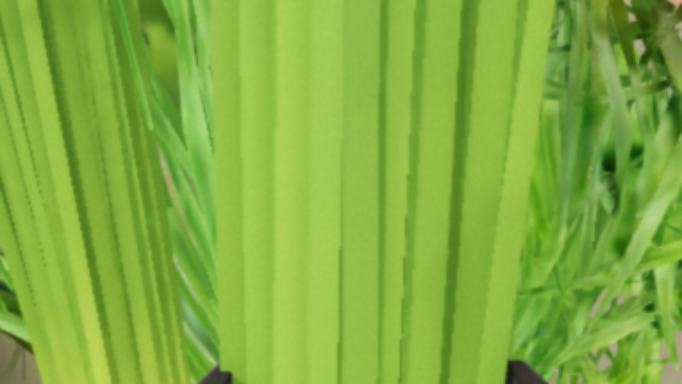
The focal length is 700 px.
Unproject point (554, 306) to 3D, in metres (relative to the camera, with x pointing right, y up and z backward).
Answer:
(0.077, -0.041, -0.249)

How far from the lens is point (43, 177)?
19.4cm

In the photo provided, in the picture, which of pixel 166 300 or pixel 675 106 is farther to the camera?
pixel 675 106

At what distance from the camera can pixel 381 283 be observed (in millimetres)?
97

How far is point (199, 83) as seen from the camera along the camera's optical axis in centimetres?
21.0

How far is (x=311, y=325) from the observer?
0.099m

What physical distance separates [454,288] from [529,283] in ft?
0.476

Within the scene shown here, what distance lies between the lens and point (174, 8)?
20.6cm

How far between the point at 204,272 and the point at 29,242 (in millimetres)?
59

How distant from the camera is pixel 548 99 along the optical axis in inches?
8.55

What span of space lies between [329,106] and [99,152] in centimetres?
11.9

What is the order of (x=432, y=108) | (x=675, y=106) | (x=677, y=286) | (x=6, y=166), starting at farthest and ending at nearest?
(x=677, y=286) → (x=675, y=106) → (x=6, y=166) → (x=432, y=108)

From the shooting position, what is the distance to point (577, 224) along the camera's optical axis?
0.227 m

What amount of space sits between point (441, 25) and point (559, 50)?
0.128 meters

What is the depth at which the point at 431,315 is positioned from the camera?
9.6 centimetres

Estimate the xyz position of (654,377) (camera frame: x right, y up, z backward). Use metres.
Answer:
(0.137, -0.081, -0.302)

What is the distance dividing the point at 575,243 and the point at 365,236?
21.0cm

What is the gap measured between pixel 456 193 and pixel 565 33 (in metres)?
0.134

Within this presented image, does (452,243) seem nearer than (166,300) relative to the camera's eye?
Yes

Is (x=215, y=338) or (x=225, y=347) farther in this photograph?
(x=215, y=338)

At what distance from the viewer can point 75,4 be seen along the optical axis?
183 mm

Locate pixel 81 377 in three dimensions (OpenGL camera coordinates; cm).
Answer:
(-7.8, -5.6, -21.0)

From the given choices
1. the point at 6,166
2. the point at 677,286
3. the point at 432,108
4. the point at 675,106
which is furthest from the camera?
the point at 677,286
